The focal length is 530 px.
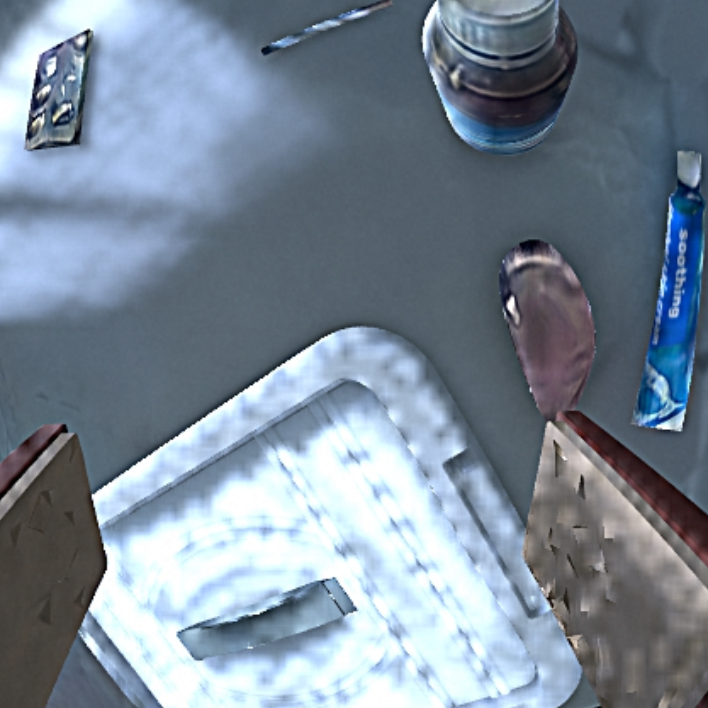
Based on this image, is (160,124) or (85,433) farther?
(85,433)

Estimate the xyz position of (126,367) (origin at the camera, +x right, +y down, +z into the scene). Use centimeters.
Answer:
(-12.5, 0.6, 27.2)

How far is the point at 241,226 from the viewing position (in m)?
0.241

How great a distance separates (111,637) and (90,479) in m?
0.124

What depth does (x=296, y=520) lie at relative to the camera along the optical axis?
0.814 feet

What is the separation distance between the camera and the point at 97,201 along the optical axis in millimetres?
261

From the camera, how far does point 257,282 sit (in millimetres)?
243

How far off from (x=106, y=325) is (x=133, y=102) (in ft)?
0.409

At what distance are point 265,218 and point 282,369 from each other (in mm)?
71

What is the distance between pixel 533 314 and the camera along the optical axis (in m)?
0.197

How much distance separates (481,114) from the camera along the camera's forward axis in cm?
14.9

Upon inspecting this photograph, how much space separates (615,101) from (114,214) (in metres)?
0.250

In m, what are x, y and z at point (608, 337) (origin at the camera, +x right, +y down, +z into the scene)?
(0.107, -0.009, 0.205)

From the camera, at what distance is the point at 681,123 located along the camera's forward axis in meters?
0.181

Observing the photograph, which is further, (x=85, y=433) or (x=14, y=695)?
(x=85, y=433)

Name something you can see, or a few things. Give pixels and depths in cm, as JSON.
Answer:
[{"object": "bottle", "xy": [484, 60], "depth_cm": 12.1}, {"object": "blue tube", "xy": [681, 253], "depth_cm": 18.0}, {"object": "silver blister pack", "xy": [55, 129], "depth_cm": 25.6}, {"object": "white box lid", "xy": [410, 629], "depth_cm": 24.2}]

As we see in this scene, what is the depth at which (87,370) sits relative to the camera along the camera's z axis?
281 millimetres

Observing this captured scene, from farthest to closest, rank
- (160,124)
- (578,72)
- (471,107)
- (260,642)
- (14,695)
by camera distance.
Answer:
1. (260,642)
2. (160,124)
3. (578,72)
4. (471,107)
5. (14,695)
